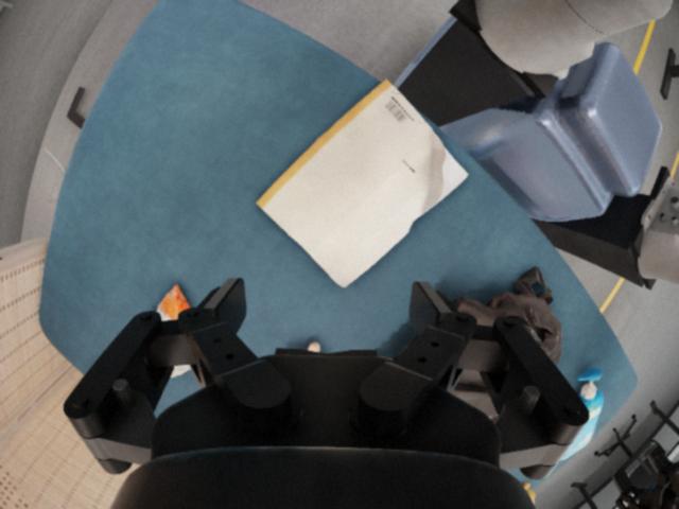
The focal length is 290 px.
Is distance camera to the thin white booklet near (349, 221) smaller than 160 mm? no
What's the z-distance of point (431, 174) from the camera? roughly 322 mm
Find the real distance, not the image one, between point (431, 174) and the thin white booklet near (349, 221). roughly 110 mm
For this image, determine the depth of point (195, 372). roughly 95 mm
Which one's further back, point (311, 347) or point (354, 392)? point (311, 347)
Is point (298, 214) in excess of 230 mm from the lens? yes
